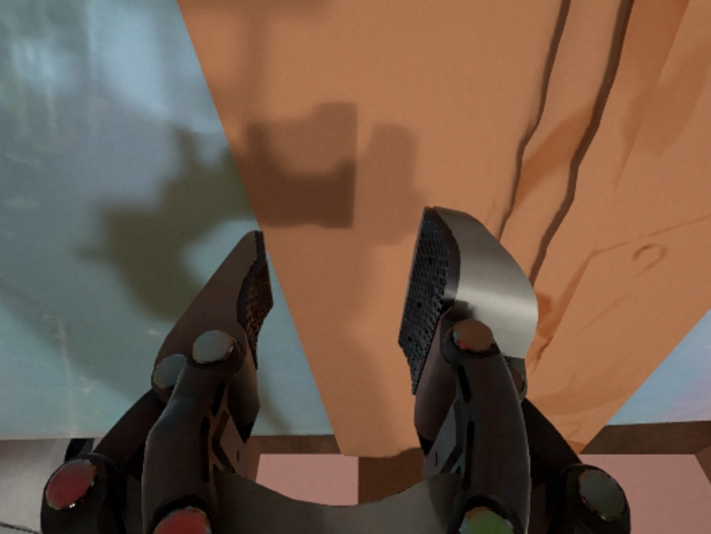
Prompt: If I'm looking through this camera, how far away is point (317, 154) (inches)? Roughly is fine.
Response: approx. 6in

Prompt: which of point (281, 251) and point (551, 155) does the camera see from farther away
Response: point (281, 251)

Prompt: Give me the depth of point (458, 139). I need it in inches. Roughly is fine.
Response: approx. 6in

Prompt: Which one is farther, camera-wise: point (386, 513) or point (568, 312)?
Response: point (568, 312)

Prompt: Distance from point (281, 251) to point (458, 139) (inches)? Roughly is fine.
Response: approx. 4in

Prompt: Please determine how far apart point (371, 523) and point (568, 312) are. I need it in inches. Roughly is fine.
Response: approx. 9in

Prompt: Next, the distance between point (386, 513) and point (551, 155). I need it in inches. Roughly is fine.
Response: approx. 6in

